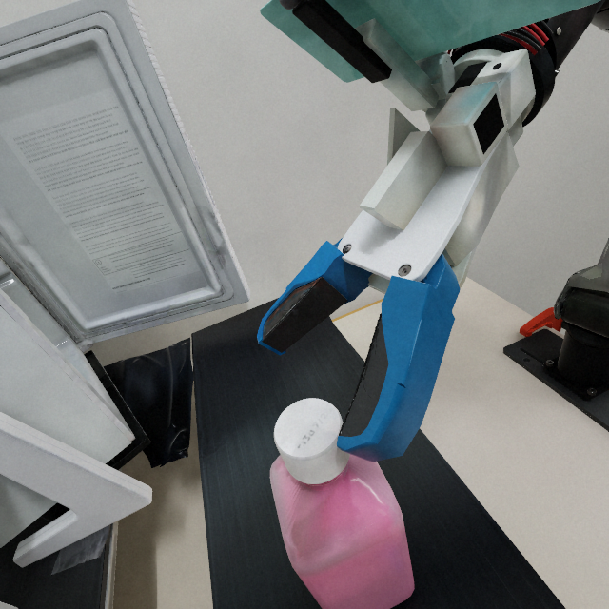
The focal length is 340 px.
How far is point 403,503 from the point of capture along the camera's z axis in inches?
12.60

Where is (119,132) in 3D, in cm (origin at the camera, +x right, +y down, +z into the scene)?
(-24.4, -22.6, 44.5)

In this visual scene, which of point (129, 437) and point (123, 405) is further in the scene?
point (123, 405)

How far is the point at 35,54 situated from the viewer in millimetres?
388

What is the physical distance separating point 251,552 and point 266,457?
0.10m

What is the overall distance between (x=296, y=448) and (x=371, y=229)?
12.8cm

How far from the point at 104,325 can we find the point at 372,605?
1.849ft

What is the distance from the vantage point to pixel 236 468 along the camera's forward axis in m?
0.39

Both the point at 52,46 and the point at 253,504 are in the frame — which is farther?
the point at 52,46

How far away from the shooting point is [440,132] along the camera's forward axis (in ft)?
0.54

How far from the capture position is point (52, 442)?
0.31 m

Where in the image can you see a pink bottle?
(326, 542)

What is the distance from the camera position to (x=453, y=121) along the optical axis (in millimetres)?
157

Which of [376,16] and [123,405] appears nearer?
[376,16]

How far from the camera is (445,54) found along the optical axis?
0.18 m

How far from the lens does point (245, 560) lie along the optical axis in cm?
31.4

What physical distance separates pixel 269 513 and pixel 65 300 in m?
0.48

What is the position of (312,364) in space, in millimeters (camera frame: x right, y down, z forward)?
(12, 90, 500)
